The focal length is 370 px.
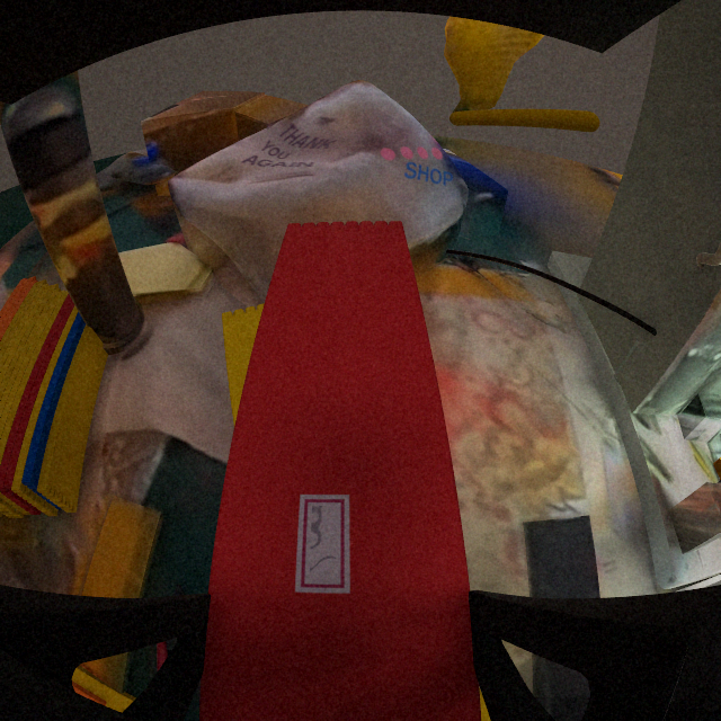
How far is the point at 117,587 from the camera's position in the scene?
16.2 centimetres

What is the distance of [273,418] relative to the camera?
5.09 inches

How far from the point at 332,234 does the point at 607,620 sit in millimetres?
223

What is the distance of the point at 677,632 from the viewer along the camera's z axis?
0.02 metres

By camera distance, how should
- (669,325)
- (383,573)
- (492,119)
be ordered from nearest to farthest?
(383,573) → (669,325) → (492,119)

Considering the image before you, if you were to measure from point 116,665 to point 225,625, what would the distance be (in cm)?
15.0

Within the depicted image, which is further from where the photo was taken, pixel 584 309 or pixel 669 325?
pixel 584 309

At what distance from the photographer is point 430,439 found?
0.404ft

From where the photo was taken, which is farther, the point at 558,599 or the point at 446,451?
the point at 446,451

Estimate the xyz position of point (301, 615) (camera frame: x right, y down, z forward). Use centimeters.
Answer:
(-1.6, 7.0, 8.4)

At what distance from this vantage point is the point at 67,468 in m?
0.20

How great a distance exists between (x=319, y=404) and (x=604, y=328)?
0.29 m

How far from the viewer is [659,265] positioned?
0.21 m

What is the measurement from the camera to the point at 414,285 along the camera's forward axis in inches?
7.18

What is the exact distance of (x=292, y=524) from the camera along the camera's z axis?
4.05 inches

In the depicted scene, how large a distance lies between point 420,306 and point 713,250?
0.649 feet

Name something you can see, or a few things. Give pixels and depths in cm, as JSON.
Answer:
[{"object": "yellow strip", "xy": [126, 551], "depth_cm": 17.8}]

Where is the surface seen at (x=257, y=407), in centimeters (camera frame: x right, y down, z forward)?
(-3.8, 1.7, 13.2)
